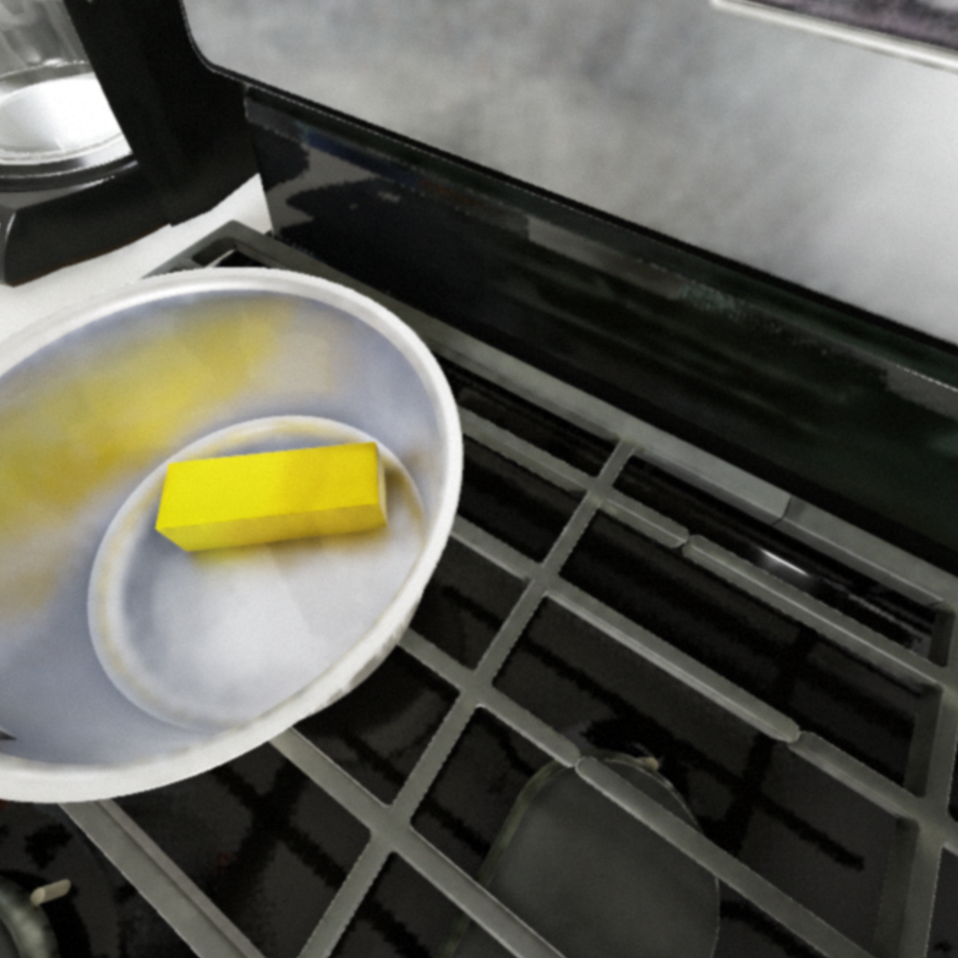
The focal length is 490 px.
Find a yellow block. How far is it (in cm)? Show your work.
Location: (260, 505)
Opposite edges: (158, 509), (384, 485)
Size in the image = √((384 − 158)² + (509 − 485)²) = 227 px
Real size ≈ 8.4 cm
Distance = focal length × real size / size in the image = 490 × 8.4 / 227 = 18.1 cm
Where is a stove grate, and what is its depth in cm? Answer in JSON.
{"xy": [934, 737], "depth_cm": 17.5}
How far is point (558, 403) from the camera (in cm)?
24.7
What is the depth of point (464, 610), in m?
0.258
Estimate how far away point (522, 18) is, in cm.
16.5
